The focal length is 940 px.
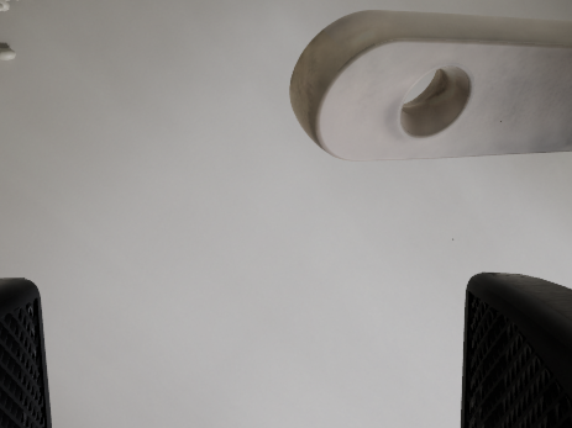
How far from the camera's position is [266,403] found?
278 millimetres

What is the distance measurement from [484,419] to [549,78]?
0.282 ft

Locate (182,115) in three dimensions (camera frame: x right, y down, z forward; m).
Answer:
(-0.024, -0.023, 0.215)

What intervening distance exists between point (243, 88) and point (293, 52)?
0.048ft

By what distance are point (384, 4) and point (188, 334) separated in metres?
0.099

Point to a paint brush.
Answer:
(357, 85)

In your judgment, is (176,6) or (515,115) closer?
(515,115)

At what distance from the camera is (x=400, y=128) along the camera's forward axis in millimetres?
153

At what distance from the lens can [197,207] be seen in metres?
0.230

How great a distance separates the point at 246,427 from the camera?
0.278m

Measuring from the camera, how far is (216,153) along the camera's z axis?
0.225m

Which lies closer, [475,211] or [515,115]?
[515,115]

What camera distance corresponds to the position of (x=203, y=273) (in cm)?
24.1

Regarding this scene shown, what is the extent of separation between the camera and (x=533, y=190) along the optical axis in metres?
0.291

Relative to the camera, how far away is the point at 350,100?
144 mm

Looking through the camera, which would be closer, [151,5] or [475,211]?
[151,5]

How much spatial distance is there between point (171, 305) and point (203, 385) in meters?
0.032

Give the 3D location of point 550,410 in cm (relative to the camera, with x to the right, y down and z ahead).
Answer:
(2.1, 1.6, 7.5)
